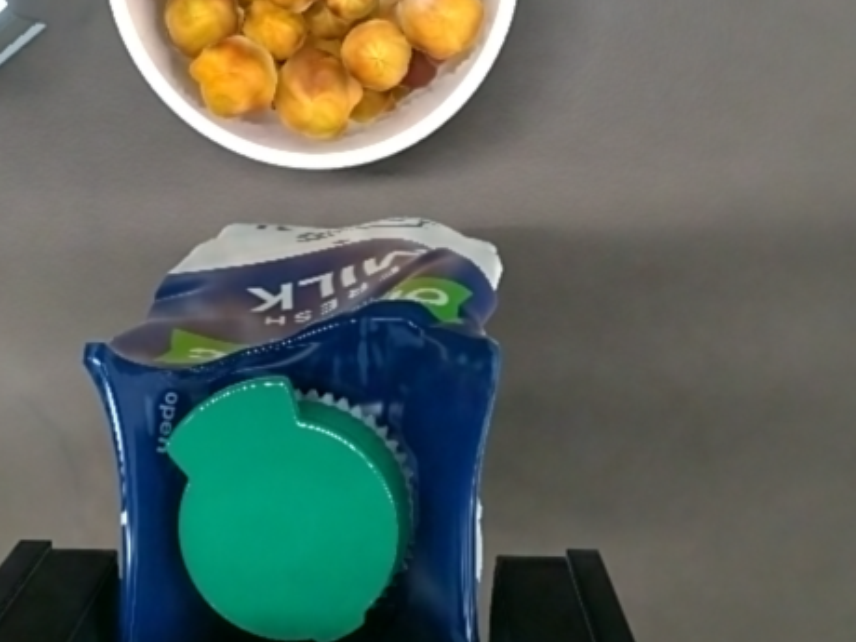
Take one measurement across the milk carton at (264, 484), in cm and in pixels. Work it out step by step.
Actual size ~ 4.7 cm
Edge pixels: (119, 484), (477, 484)
Size in pixels = 477 - 119 = 358 px
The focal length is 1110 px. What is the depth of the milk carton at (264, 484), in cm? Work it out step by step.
Distance = focal length * actual size / size in pixels = 1110 * 4.7 / 358 = 14.6 cm
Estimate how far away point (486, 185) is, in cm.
38.6
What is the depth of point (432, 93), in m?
0.338
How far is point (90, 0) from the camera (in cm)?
38.0
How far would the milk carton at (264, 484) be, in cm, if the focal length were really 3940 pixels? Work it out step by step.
Distance = focal length * actual size / size in pixels = 3940 * 4.7 / 358 = 51.7 cm
